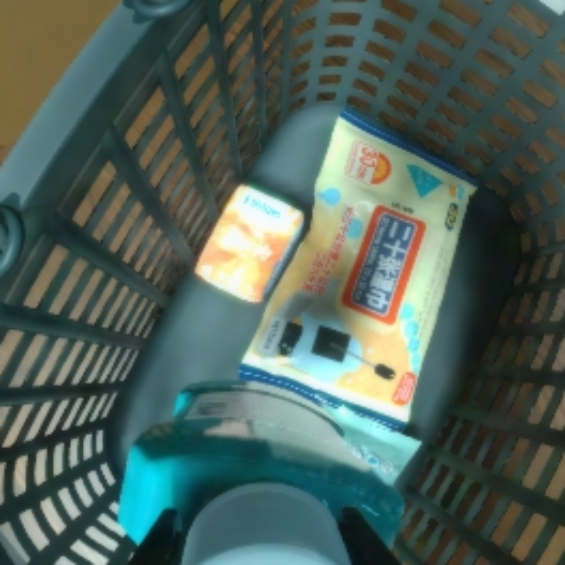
Comparing the grey plastic basket located at (97, 105) with the spot at (7, 16), the object at greater depth is the spot at (7, 16).
From the lens, the spot at (11, 326) is about 0.16 meters away.
The vector from the spot at (409, 559) to the grey plastic basket located at (97, 105) has a length of 0.32 meters.
Comparing the spot at (463, 99) and the spot at (236, 13), the smaller distance from the camera belongs to the spot at (236, 13).
The distance from the camera to the spot at (474, 172) comes out to 0.44 meters.
Between the spot at (108, 197) and the spot at (409, 559), the one lying at greater depth is the spot at (409, 559).
